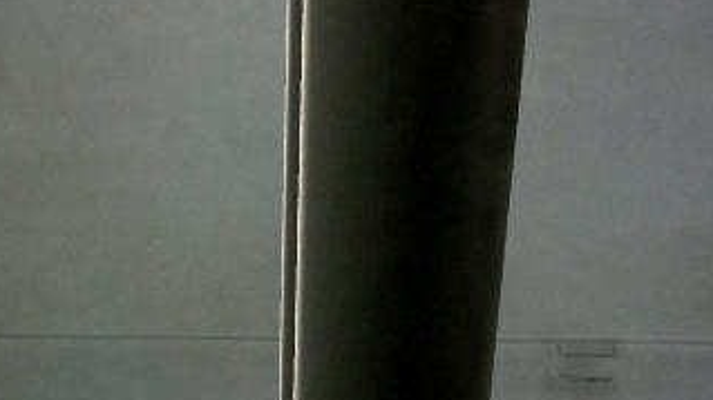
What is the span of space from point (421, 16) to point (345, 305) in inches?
0.56

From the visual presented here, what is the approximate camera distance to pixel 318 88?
0.231 ft

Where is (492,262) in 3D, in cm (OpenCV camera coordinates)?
(0.6, 0.3, 7.5)

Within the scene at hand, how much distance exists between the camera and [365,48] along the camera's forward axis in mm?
68

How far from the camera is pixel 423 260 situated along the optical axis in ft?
0.236

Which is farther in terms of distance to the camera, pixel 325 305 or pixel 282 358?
pixel 282 358

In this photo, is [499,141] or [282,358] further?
[282,358]

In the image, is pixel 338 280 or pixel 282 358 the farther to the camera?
pixel 282 358

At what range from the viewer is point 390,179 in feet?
0.230

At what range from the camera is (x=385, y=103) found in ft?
0.225

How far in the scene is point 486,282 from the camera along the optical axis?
0.075 m

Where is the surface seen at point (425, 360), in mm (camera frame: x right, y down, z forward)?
(3, 7, 75)

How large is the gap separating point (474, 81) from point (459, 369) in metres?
0.014

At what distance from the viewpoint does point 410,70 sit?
0.222ft

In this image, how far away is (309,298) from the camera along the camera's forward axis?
7.6 centimetres

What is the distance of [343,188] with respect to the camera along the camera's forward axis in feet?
0.234

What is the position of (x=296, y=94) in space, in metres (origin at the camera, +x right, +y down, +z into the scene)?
(-0.004, -0.007, 0.115)
